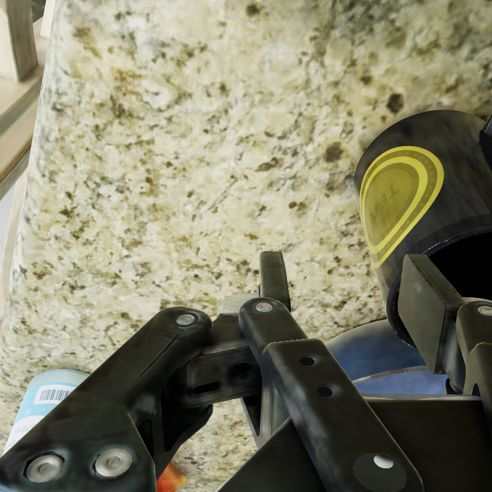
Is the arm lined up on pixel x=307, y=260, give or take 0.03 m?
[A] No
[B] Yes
[A]
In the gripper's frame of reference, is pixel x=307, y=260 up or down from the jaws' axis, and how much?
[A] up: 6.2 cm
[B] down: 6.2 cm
[B]
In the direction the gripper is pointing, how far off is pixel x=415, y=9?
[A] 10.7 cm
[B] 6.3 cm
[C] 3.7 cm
[A]
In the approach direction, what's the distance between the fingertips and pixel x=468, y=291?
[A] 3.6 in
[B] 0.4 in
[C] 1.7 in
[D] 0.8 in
[A]
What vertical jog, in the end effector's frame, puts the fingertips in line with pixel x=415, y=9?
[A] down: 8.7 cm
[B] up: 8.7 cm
[B]
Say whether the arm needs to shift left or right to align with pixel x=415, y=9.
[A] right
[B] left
[A]
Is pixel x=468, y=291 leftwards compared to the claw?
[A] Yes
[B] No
[B]
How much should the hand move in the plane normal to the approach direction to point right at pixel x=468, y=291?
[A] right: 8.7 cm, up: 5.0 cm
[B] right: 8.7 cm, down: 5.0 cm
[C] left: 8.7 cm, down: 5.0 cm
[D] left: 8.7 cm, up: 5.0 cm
[B]
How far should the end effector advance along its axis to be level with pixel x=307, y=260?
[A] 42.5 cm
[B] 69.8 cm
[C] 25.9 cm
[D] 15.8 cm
[D]
